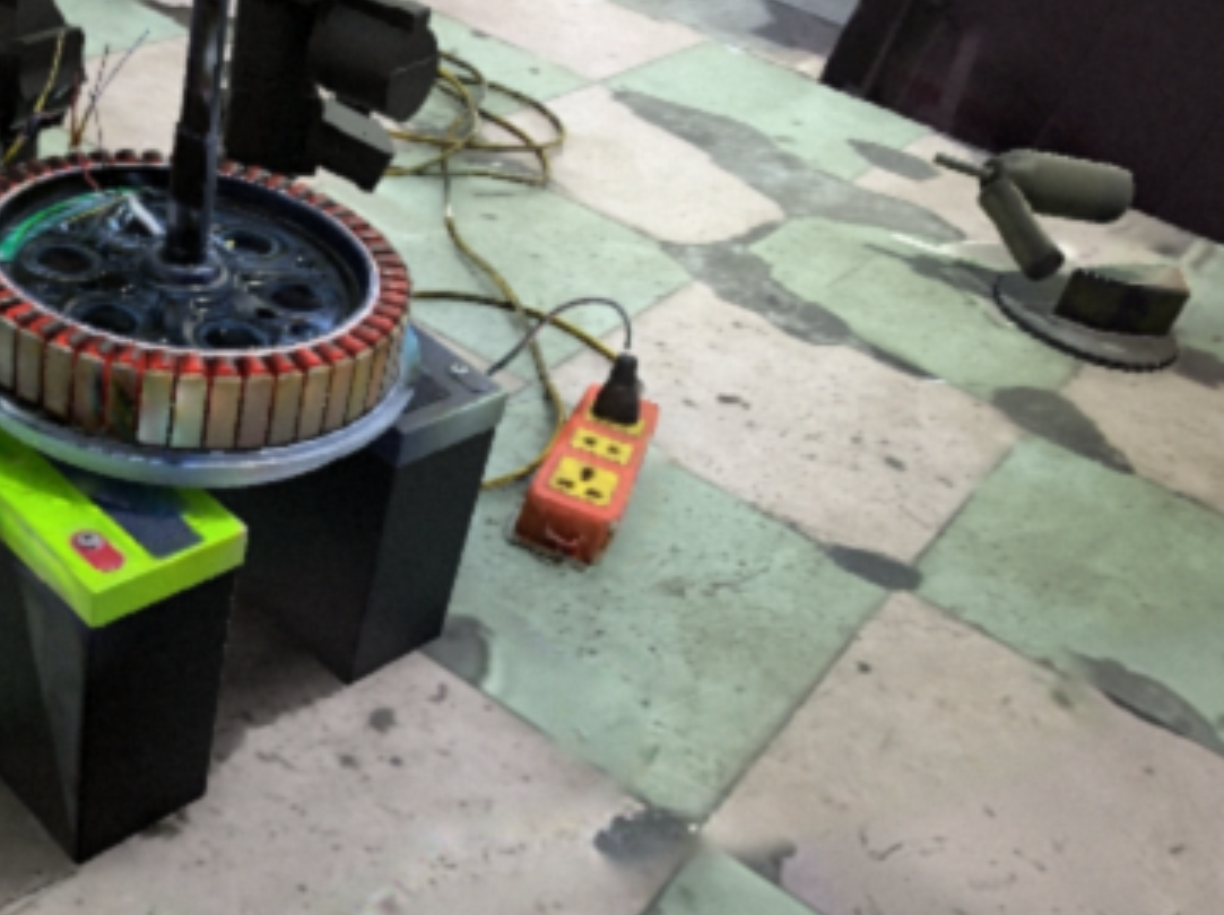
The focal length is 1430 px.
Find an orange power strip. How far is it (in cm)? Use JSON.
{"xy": [581, 472], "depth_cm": 91.4}
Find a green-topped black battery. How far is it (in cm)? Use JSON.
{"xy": [103, 587], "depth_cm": 55.3}
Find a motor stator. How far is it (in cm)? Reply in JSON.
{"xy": [266, 282], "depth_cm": 66.6}
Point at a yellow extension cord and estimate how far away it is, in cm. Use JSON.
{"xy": [418, 171], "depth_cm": 128.7}
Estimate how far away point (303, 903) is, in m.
0.665
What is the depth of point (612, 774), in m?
0.765
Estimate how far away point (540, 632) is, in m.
0.844
